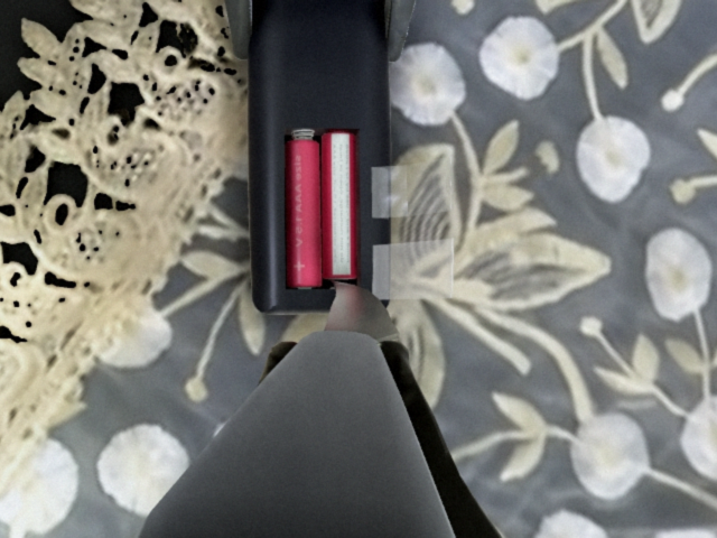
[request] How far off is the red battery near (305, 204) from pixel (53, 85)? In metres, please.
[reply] 0.09
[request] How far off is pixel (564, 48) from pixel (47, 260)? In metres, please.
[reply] 0.18
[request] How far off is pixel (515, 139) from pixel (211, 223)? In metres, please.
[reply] 0.10
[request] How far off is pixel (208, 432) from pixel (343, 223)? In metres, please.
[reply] 0.08
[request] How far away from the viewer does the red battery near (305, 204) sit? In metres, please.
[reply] 0.24
